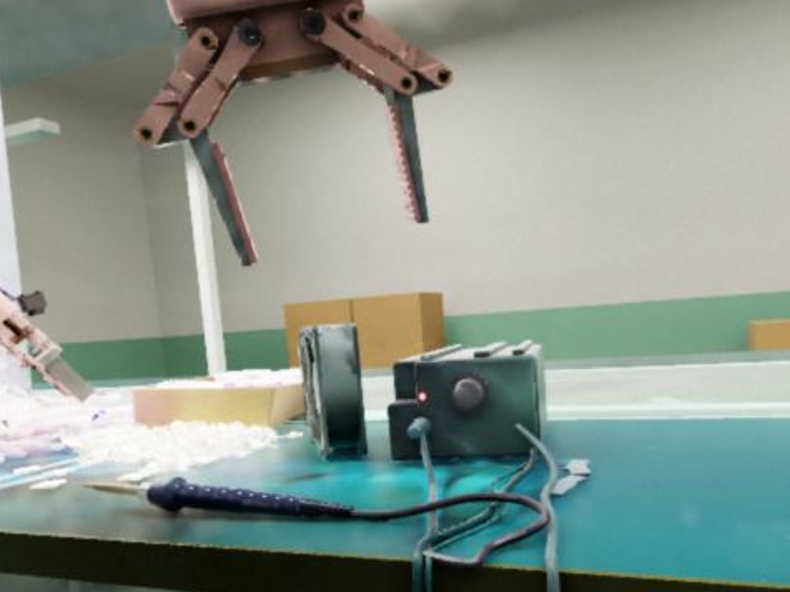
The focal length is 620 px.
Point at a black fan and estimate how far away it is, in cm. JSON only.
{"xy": [320, 370], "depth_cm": 53.8}
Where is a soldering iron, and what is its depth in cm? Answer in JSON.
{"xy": [160, 496], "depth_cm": 40.7}
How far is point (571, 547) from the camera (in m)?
0.31
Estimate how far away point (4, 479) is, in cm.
56.6
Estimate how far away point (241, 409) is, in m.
0.73
